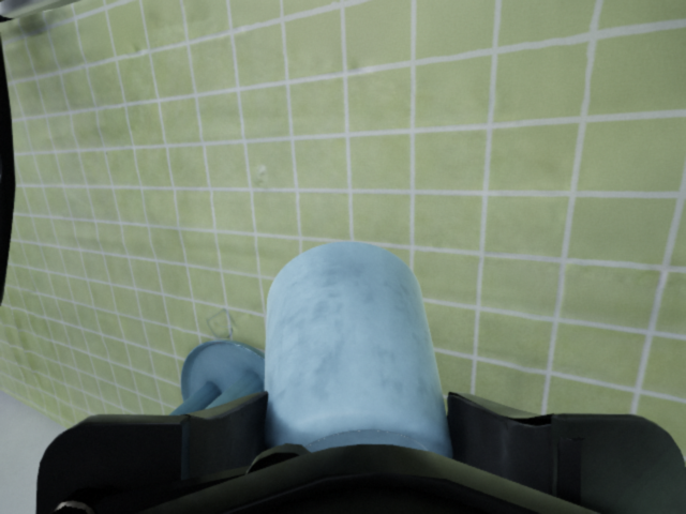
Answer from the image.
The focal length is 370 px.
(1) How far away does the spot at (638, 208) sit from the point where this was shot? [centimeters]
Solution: 19.9 cm
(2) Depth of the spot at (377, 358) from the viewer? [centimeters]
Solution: 11.1 cm
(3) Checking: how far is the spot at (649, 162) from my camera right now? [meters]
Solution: 0.191 m
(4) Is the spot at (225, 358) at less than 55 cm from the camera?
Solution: yes
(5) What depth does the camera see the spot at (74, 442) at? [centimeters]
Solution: 6.2 cm
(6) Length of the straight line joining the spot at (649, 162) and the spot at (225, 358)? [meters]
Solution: 0.380 m
